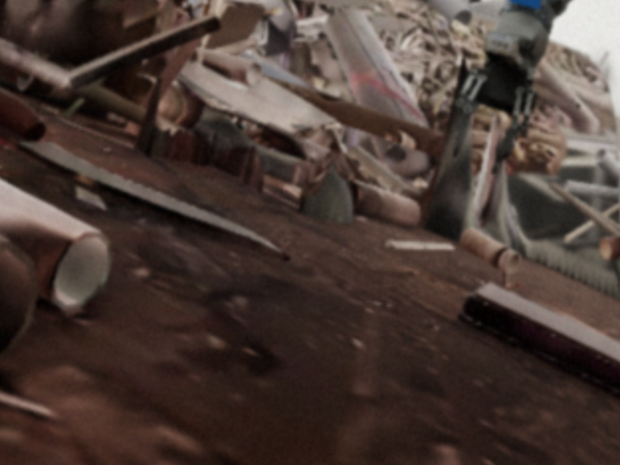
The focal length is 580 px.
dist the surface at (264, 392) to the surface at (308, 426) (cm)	1.4
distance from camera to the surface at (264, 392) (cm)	13.1
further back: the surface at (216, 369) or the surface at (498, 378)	surface at (498, 378)
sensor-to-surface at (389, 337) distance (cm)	21.9
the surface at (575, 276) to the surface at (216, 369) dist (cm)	137.8
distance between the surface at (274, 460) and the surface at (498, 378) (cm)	14.1
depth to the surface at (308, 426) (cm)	12.2
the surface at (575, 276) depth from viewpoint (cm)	133.1
